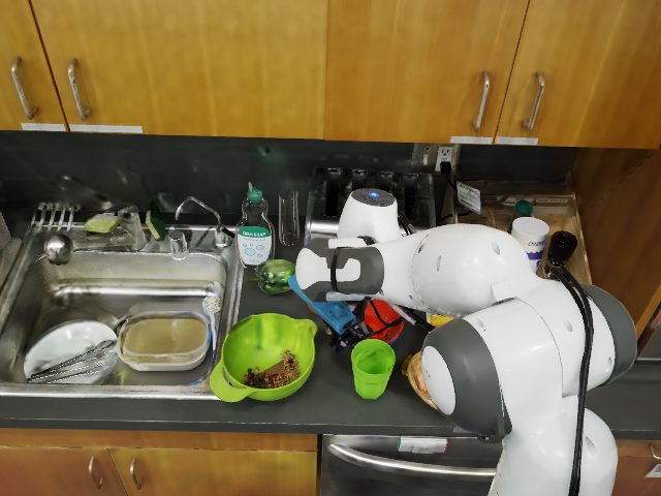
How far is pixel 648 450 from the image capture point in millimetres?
1441

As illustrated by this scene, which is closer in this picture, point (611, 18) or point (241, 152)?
point (611, 18)

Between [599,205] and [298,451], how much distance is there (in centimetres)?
84.9

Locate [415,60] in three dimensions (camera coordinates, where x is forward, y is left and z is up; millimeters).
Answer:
(1081, -138, 304)

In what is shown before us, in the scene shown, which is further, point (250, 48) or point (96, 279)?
point (96, 279)

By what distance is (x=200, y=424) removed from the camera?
132.3 cm

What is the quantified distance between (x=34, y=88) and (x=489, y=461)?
1149mm

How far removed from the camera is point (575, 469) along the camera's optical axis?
59.1 centimetres

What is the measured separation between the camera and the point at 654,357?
1.411 metres

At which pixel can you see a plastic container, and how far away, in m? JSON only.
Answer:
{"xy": [142, 333], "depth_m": 1.587}

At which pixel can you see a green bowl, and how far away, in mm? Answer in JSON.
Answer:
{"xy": [291, 339], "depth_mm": 1416}

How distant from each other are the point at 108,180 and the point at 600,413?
4.103 feet

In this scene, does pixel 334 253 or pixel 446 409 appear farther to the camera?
pixel 334 253

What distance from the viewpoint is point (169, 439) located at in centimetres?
141.6

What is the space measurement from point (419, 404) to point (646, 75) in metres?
0.739

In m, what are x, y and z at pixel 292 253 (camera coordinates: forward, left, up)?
(1.646, 0.093, -0.014)

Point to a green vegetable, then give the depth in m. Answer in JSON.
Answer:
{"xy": [269, 271], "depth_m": 1.501}

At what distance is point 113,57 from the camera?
108.2cm

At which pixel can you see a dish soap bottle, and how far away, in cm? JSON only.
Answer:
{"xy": [247, 244], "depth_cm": 153.1}

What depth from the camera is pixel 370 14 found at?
3.364 ft

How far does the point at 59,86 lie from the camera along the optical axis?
112.2 centimetres
